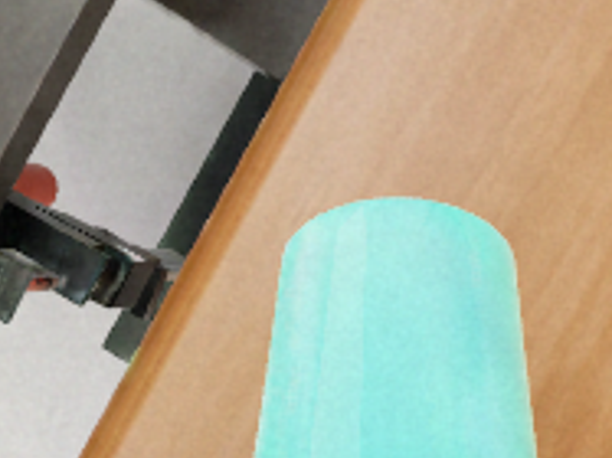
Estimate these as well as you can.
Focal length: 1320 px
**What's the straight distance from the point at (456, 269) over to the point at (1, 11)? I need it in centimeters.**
approximately 22.4 centimeters

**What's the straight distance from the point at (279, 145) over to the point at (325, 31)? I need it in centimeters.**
approximately 3.0 centimeters

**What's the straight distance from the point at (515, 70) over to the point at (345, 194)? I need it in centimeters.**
approximately 5.0 centimeters

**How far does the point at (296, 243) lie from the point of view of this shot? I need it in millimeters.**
approximately 216 millimeters

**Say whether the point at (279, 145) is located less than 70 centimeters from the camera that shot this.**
yes

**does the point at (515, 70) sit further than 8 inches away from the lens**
yes

